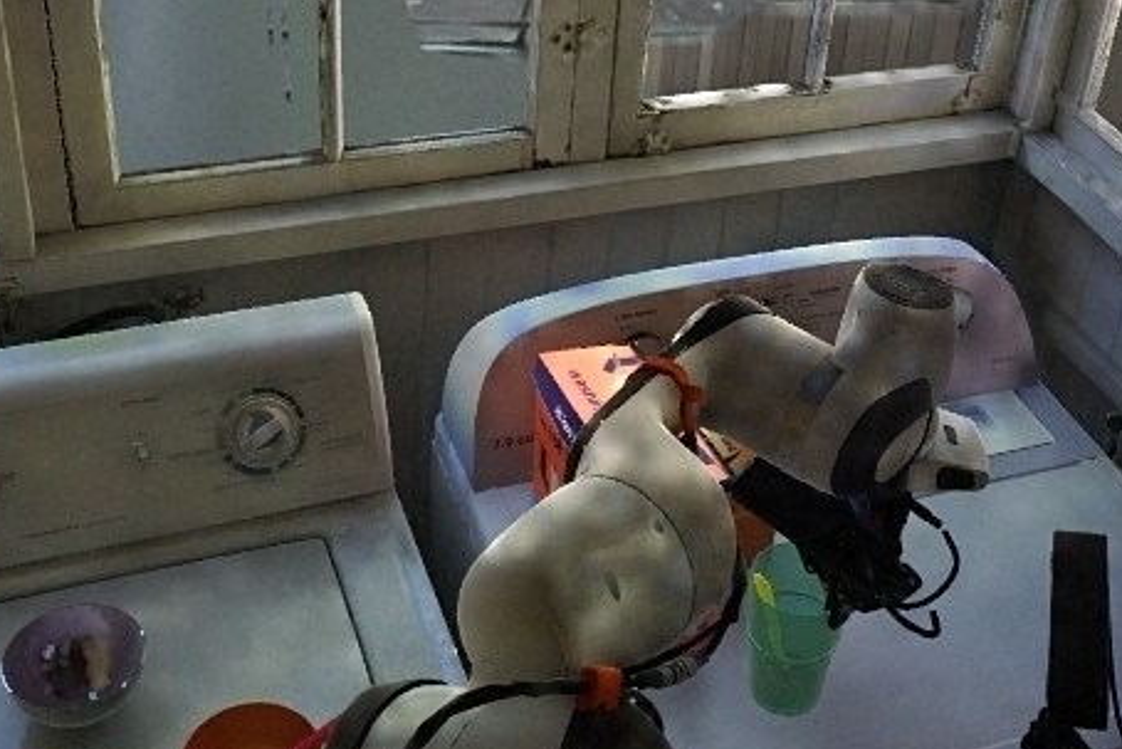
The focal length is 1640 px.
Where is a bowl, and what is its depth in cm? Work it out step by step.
Location: (95, 646)
Edge pixels: (25, 714), (125, 613)
Apparent size = √((125 - 25)² + (714 - 613)²) = 142 px
Actual size ≈ 12.5 cm
Depth = focal length × actual size / apparent size = 1640 × 12.5 / 142 = 144.4 cm
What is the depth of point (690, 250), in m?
2.142
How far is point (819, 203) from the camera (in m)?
2.181
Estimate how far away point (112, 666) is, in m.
1.511
